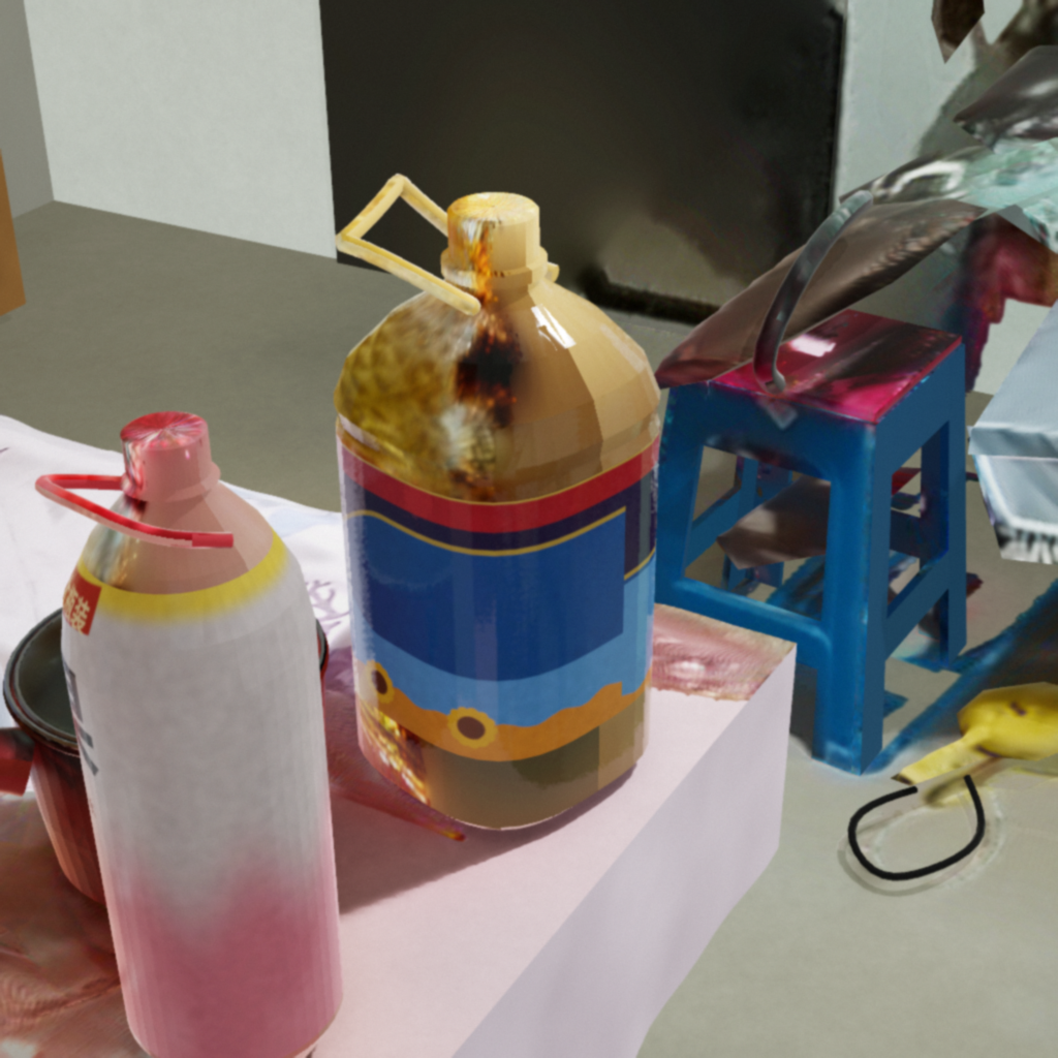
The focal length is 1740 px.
the large yellow oil bottle seen at x=462, y=691 measured width: 166 millimetres
the large yellow oil bottle seen at x=462, y=691 z distance from camera: 903 millimetres
